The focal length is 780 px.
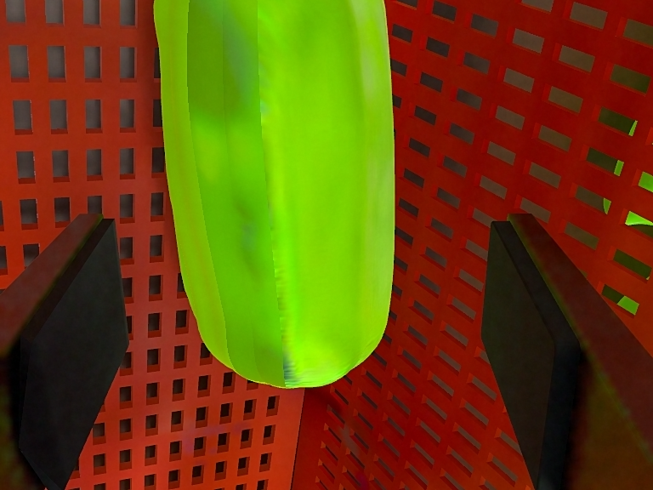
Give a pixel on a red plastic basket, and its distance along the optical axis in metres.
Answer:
(493, 48), 0.154 metres

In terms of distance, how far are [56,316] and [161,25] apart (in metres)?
0.068

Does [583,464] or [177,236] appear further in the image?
[177,236]

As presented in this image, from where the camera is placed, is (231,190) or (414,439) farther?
(414,439)

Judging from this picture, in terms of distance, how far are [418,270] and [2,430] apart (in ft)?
0.374

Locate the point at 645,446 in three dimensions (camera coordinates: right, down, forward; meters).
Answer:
(0.031, 0.019, 0.075)

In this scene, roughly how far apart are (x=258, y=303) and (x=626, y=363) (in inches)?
3.41

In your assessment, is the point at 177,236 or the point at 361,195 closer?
the point at 361,195

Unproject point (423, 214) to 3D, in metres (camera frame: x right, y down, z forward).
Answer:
(0.022, -0.007, 0.181)

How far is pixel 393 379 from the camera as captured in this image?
0.203 m

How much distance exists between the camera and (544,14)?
0.468ft

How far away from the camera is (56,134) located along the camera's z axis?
0.565ft

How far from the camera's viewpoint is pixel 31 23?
0.521ft

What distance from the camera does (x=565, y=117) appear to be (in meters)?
0.144

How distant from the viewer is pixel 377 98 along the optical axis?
0.487 feet

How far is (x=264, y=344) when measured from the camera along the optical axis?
168mm

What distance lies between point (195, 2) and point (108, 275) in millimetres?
50

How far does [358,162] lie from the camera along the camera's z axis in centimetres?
14.8
